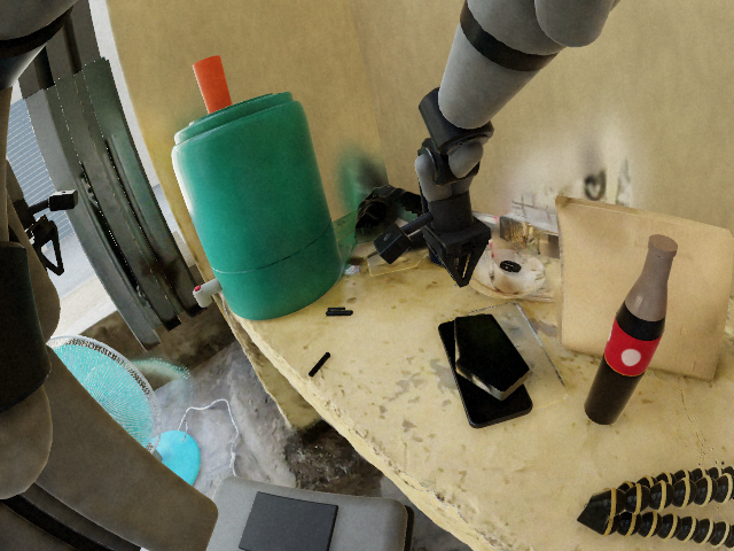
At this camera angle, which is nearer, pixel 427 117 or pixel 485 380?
pixel 427 117

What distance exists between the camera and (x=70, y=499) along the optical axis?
0.461ft

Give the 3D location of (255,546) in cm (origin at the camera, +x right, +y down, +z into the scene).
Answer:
(-23.2, 56.3, 51.2)

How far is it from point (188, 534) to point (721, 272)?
0.641 meters

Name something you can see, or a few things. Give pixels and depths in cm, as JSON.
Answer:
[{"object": "round dish", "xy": [501, 284], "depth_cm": 52.5}, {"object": "green water jug", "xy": [265, 172], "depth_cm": 47.0}, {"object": "black flexible tripod", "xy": [608, 505], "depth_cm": 18.1}, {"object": "black phone", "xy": [474, 400], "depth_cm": 35.7}, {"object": "rectangular block", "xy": [483, 340], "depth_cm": 40.2}]

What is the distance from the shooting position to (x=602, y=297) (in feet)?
1.115

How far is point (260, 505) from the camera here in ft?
1.962

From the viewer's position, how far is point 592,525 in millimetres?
191

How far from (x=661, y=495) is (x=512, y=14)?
0.348 meters

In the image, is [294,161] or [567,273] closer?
[567,273]

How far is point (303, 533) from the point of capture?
53.5 cm

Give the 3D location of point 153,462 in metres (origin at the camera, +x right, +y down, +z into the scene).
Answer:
(-0.196, 0.171, 0.232)

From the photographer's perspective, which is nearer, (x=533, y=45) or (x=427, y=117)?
(x=533, y=45)

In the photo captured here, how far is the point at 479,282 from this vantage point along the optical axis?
21.29 inches

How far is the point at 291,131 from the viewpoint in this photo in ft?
1.582

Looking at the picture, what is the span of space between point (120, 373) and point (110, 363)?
37 mm

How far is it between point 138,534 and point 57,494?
0.088 meters

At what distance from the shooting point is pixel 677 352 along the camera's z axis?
0.931 feet
